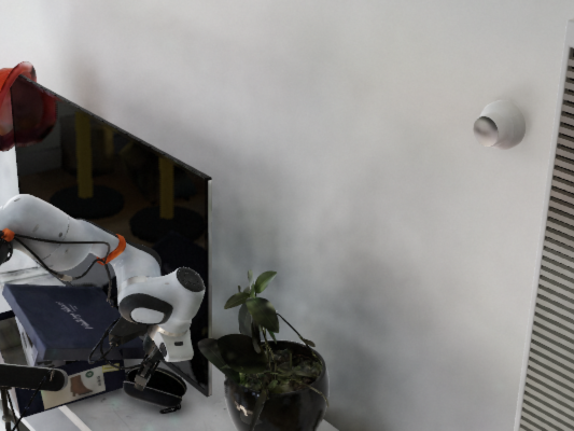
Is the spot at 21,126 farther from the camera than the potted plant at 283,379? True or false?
True

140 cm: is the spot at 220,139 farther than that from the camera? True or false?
True

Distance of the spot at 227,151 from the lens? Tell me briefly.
About 256 cm.

